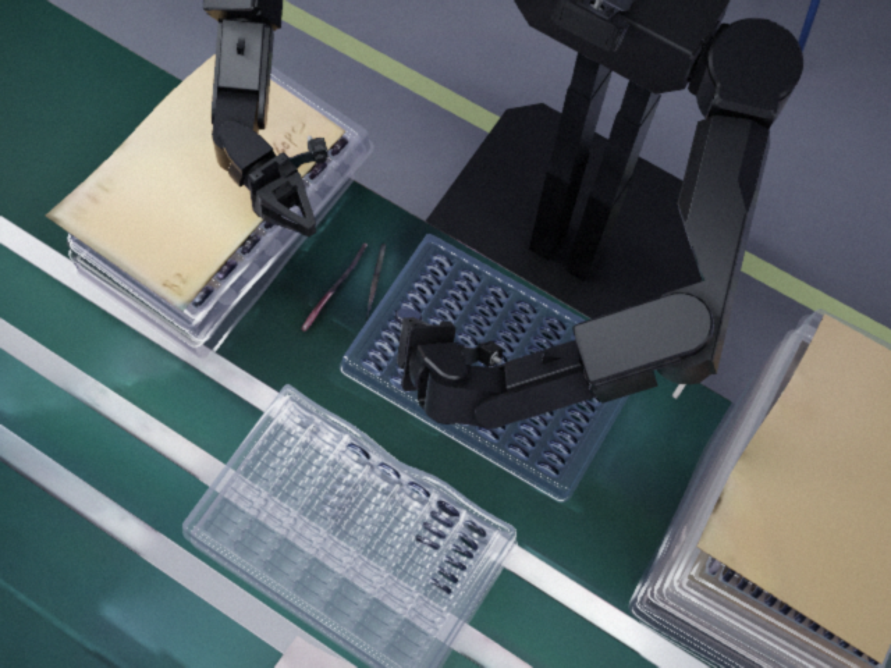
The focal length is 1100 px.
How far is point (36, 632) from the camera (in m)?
1.646
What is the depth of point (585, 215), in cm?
217.0
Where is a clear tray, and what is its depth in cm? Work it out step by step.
Position in the image: (318, 523)
Opposite edges: (231, 458), (469, 613)
Size in pixels = sqrt((469 - 231)**2 + (613 - 458)**2) = 284 px
Actual size ~ 42.2 cm
Depth = focal length * actual size / size in pixels = 1100 * 42.2 / 284 = 163.5 cm
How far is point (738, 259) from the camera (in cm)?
137.1
